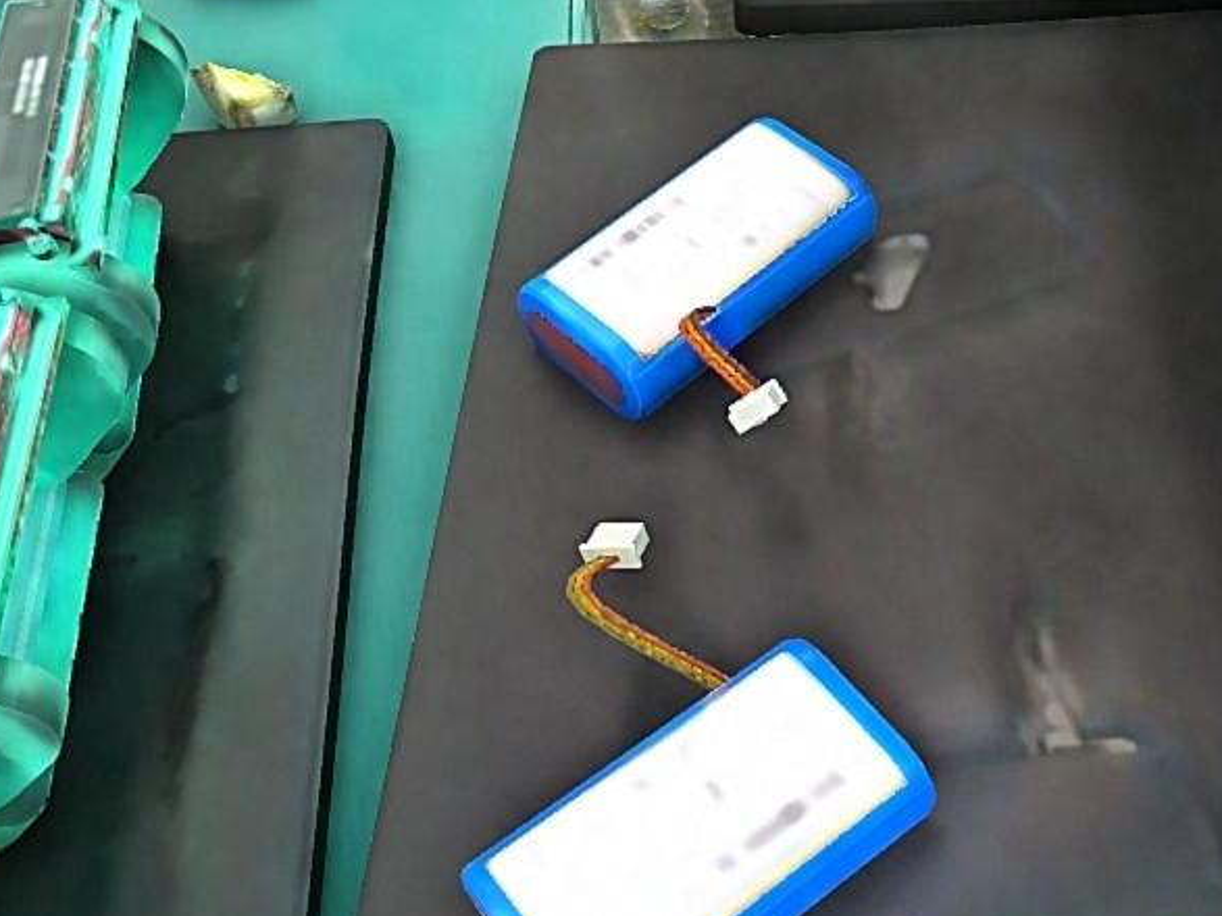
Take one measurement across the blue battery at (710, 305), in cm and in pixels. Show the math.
Physical span ~ 7.0 cm
Opposite edges: (593, 391), (869, 190)
Apparent span = sqrt((869 - 593)**2 + (391 - 190)**2) = 341 px
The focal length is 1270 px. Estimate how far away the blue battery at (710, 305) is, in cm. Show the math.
Distance = focal length * physical span / apparent span = 1270 * 7.0 / 341 = 26.1 cm
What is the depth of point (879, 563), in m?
0.231
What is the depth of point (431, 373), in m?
0.284
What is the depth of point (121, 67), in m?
0.240
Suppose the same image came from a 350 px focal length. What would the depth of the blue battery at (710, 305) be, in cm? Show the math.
Distance = focal length * physical span / apparent span = 350 * 7.0 / 341 = 7.2 cm
